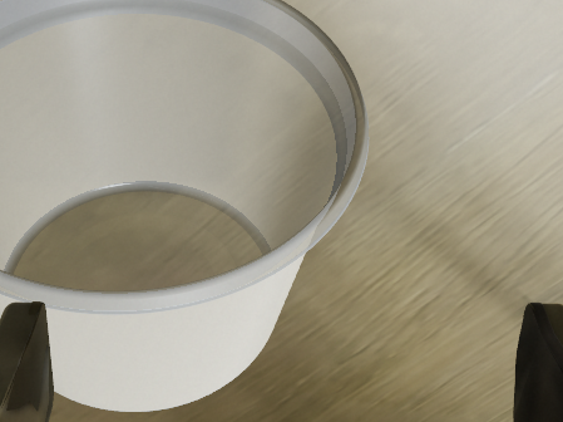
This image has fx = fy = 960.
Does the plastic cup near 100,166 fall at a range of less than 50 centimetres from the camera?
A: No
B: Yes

B

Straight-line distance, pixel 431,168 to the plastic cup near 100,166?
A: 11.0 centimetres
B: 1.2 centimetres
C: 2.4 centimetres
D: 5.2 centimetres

A

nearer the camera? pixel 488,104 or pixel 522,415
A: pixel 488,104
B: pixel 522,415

B

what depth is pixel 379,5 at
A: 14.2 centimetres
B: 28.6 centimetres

B

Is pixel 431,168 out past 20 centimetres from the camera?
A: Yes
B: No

A

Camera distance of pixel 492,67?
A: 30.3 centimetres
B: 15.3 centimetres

A

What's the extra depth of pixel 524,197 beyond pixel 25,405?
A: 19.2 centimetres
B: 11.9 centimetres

A

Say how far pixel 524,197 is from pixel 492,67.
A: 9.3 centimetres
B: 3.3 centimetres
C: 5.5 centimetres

C

